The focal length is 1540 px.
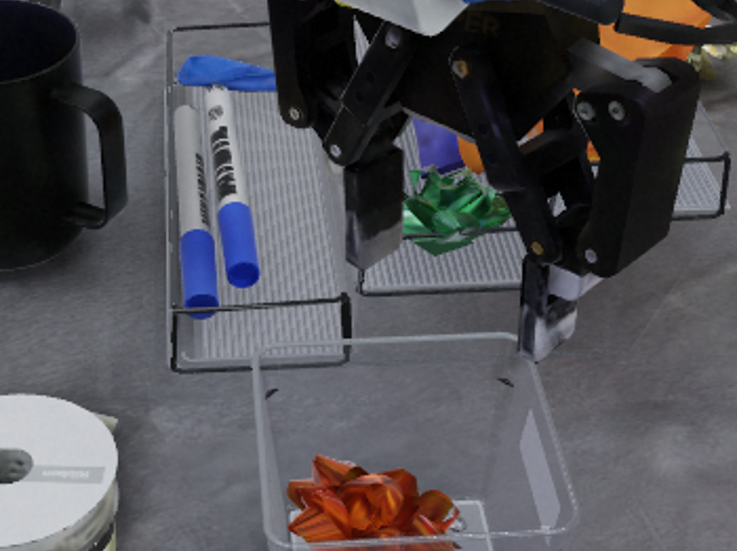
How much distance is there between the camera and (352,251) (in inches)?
19.80

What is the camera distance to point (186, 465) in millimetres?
608

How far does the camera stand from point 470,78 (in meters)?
0.420

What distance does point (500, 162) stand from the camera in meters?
0.426

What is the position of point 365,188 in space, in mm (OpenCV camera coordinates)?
(-1, -28, 490)

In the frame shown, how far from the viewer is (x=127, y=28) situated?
0.902 meters

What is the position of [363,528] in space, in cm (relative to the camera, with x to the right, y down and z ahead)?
(-0.2, 9.1, 55.5)

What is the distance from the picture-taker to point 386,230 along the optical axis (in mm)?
508

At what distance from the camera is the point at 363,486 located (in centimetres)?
54.0

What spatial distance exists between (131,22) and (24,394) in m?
0.332

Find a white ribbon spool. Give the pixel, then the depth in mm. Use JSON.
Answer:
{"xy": [36, 461], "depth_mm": 580}

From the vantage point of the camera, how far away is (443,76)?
437 millimetres
